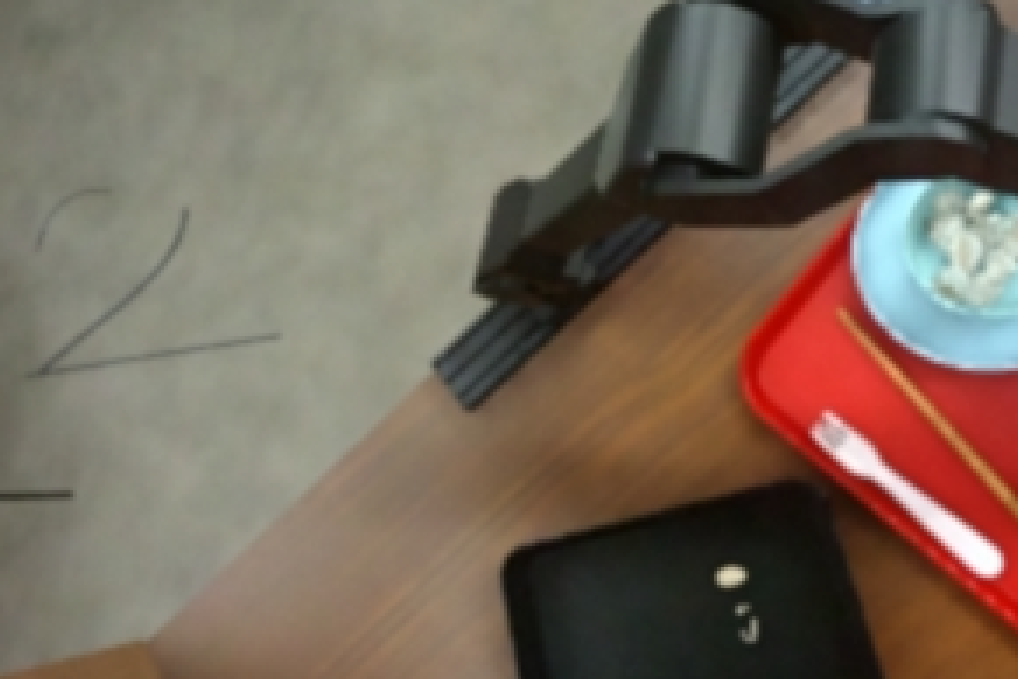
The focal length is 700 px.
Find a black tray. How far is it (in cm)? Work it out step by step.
Position in the image: (599, 638)
Edge pixels: (517, 676), (863, 607)
Size in pixels = √((863 - 517)² + (676 - 607)²) = 353 px
True size ≈ 27.3 cm
Distance = focal length · true size / size in pixels = 700 · 27.3 / 353 = 54.1 cm
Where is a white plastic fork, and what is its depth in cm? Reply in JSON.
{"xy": [967, 547], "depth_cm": 51.0}
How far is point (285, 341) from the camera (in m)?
1.66
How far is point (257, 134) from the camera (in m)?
1.83
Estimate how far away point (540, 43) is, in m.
1.65
